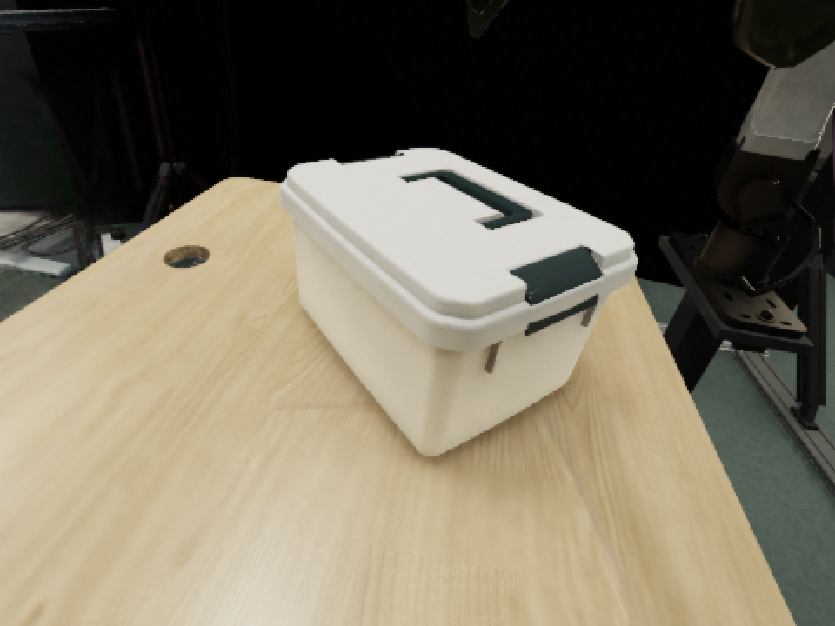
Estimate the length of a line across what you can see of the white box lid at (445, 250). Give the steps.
Real span ≈ 23.5 cm
Edge pixels: (286, 179), (579, 311)
Span in the image = √((579 − 286)² + (311 − 179)²) = 321 px
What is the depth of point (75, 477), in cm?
28.5
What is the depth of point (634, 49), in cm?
141.0
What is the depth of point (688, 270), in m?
0.53
